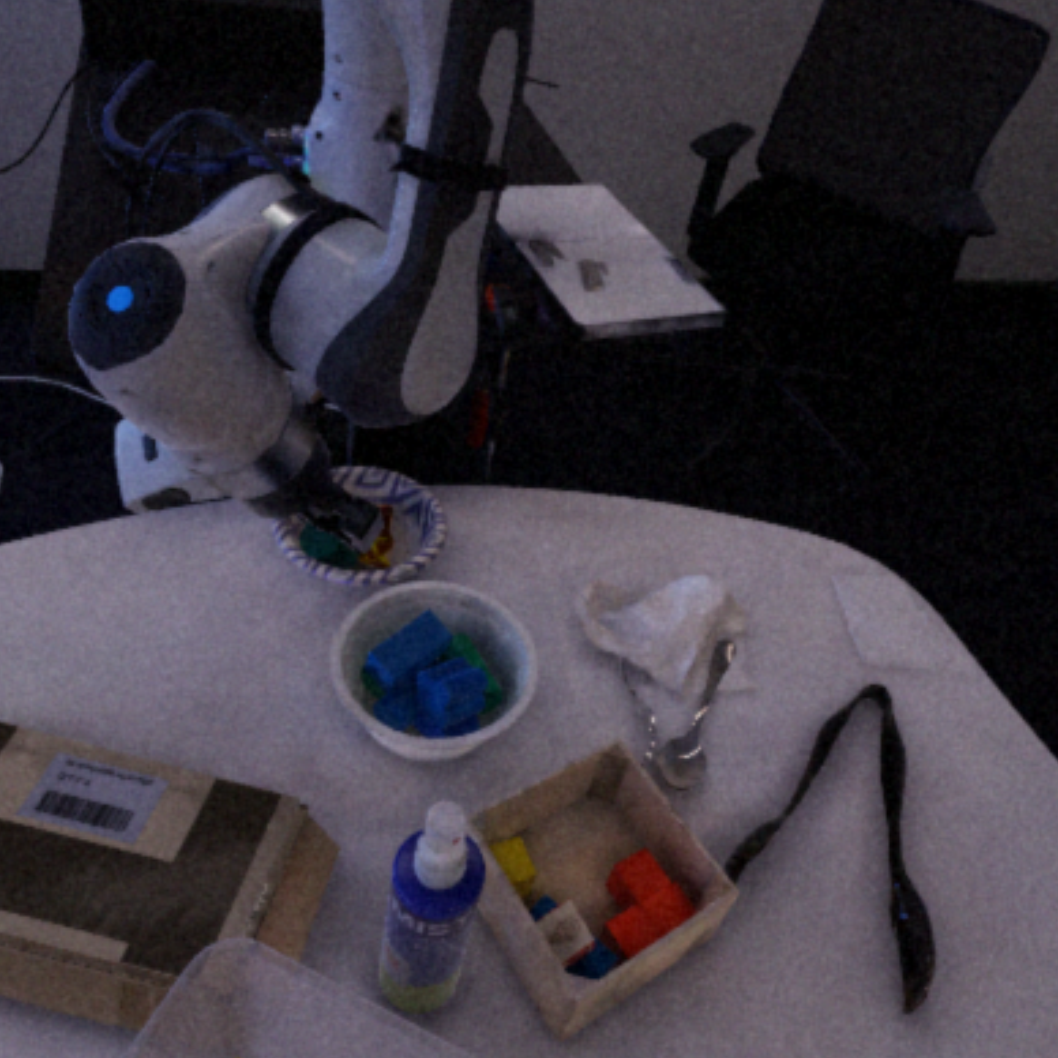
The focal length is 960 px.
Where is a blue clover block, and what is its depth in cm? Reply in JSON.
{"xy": [437, 685], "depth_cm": 69.6}
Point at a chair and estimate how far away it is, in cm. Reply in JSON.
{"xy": [822, 233], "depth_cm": 227.1}
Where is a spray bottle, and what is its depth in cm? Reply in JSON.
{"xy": [432, 920], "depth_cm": 50.3}
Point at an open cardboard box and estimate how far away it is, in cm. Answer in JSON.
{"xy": [69, 898], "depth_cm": 56.2}
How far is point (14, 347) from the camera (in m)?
2.179
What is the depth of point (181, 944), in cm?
55.3
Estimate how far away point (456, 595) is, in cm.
77.8
